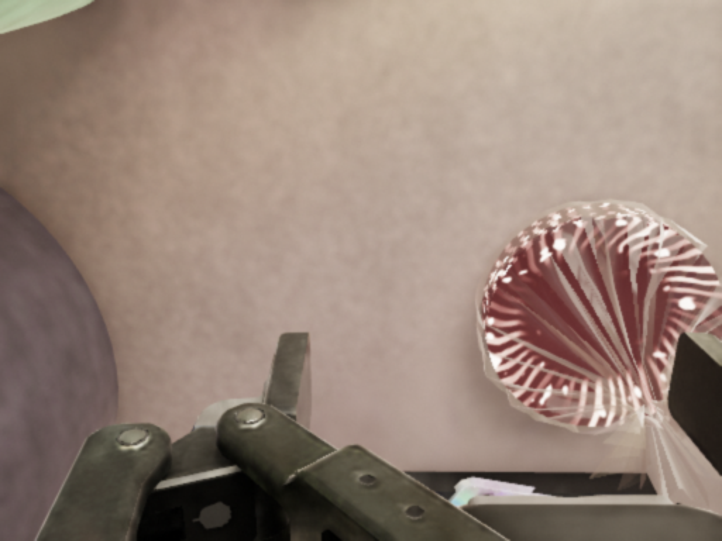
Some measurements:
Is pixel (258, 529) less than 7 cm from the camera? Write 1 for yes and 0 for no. 0
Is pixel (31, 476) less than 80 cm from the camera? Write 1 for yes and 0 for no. 1
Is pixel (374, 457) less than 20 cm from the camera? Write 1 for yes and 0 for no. 1
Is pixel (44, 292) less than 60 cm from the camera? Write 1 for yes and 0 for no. 1
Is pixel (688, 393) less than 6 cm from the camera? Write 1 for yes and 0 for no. 0
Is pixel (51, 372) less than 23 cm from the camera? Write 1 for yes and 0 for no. 0
